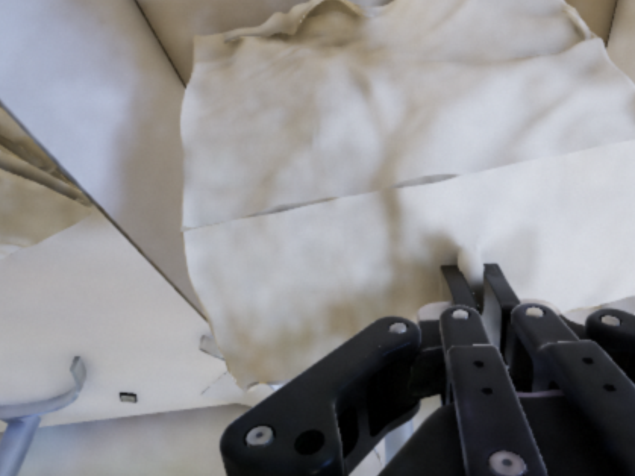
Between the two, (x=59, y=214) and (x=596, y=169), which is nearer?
(x=596, y=169)

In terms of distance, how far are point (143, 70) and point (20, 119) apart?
103 millimetres

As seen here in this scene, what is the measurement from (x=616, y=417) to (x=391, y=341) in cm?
5.3

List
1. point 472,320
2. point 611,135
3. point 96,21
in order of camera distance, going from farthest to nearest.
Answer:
1. point 96,21
2. point 611,135
3. point 472,320

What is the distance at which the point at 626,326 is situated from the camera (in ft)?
0.340

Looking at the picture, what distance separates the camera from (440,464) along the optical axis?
75 mm

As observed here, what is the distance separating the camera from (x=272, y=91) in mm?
213

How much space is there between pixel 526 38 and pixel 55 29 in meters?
0.221

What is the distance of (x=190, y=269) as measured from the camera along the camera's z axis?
17.9cm

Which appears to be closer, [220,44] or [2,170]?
[220,44]

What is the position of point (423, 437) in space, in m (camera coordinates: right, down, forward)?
(0.021, 0.039, 0.082)

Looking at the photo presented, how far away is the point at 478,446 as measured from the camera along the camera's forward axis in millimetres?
70

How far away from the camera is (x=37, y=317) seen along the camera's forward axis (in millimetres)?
587

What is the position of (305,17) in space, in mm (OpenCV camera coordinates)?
(-5, -123, 252)

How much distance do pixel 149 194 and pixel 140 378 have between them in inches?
21.12

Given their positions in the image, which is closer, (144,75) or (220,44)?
(220,44)

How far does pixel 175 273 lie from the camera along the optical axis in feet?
0.921

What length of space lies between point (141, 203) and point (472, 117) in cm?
18.4

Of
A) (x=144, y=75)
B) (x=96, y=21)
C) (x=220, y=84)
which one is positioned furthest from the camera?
(x=144, y=75)

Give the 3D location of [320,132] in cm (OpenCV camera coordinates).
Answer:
(0.2, -4.4, 18.6)

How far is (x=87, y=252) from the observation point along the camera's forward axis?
48.7 cm

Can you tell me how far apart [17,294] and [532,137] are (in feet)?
1.892

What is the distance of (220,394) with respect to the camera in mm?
756
